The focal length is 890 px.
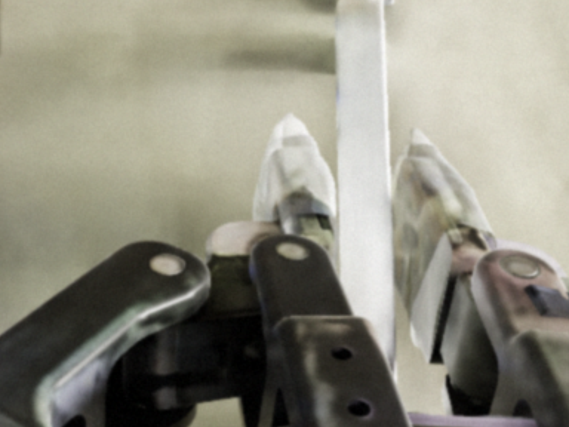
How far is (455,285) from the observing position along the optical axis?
0.142 meters

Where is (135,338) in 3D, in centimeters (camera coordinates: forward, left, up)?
(11.0, 1.9, -1.6)

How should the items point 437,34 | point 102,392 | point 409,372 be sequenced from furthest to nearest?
1. point 437,34
2. point 409,372
3. point 102,392

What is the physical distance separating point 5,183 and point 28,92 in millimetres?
24

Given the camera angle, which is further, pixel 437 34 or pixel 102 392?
pixel 437 34

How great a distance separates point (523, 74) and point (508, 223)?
3.3 centimetres

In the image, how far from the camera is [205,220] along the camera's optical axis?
0.197 meters

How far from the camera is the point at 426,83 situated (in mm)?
200

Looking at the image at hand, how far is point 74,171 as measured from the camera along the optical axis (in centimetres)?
20.5

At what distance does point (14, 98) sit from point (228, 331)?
0.121 meters

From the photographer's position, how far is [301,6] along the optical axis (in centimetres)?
21.0

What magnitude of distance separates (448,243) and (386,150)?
2.7 cm

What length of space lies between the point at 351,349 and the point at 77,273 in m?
0.111

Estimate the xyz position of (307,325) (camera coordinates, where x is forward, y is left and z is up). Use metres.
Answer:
(0.104, -0.003, -0.013)

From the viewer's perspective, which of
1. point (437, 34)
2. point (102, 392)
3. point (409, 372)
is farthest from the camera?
point (437, 34)

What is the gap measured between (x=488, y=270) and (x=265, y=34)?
0.099 meters

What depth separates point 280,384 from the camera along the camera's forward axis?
4.00 inches

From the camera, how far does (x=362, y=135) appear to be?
0.538 feet

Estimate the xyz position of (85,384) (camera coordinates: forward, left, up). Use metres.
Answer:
(0.101, 0.023, -0.020)

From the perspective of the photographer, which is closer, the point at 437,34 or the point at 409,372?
the point at 409,372

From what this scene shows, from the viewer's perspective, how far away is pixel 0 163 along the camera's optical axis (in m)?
0.208

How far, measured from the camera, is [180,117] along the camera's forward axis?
0.674ft
